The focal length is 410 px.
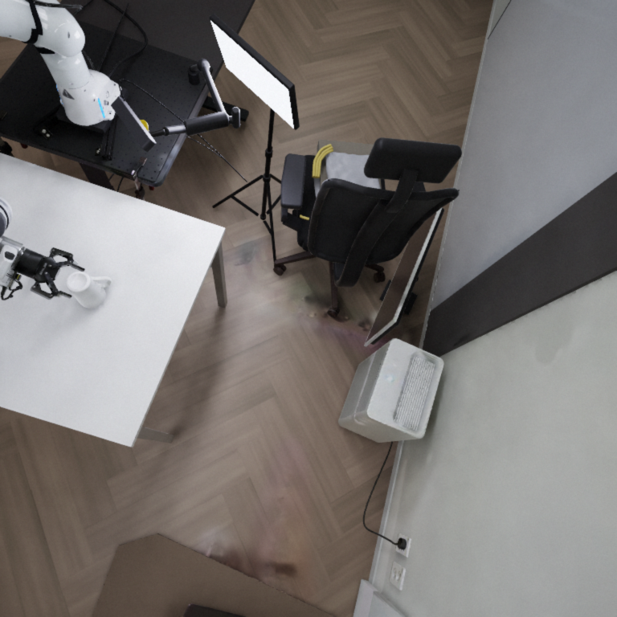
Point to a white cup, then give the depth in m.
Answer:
(91, 292), 1.268 m

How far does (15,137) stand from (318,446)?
1772mm

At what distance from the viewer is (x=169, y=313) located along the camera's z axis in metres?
1.373

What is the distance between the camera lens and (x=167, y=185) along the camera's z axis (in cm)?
236.9

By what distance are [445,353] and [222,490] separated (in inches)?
47.82

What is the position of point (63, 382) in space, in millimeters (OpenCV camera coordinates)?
(-751, 226, 1253)

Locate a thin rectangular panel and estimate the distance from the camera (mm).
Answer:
(392, 308), 1831 mm

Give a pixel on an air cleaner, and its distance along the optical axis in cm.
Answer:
(388, 406), 161.8 cm

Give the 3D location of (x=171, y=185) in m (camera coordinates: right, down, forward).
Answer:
(-0.797, -0.717, 2.374)

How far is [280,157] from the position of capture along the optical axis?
2564 mm

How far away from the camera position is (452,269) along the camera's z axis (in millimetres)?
2170

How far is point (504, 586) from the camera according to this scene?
104.5 cm

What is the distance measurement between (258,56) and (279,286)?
1.235 m

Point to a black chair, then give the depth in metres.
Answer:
[333,235], 1.631 metres

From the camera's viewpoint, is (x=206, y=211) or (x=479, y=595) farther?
(x=206, y=211)

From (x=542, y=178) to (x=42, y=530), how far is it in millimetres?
2480

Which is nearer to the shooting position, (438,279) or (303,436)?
(303,436)

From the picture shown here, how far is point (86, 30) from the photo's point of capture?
1627 mm

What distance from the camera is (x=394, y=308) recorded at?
1.770 meters

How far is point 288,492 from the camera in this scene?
1.922 metres

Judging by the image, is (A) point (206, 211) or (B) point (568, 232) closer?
(B) point (568, 232)
